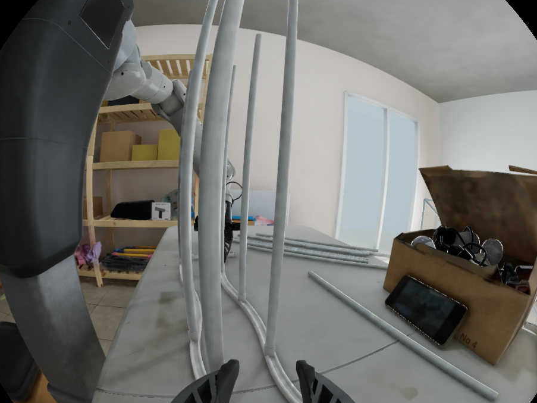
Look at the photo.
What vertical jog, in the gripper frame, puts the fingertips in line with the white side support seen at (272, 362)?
Down 10.0 centimetres.

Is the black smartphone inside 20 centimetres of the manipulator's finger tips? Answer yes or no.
No.

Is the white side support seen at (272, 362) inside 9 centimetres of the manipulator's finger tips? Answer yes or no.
No.

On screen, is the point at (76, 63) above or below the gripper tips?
Above.

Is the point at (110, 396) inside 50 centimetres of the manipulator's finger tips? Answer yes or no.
Yes.

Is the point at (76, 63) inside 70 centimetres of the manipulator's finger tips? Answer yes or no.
Yes.

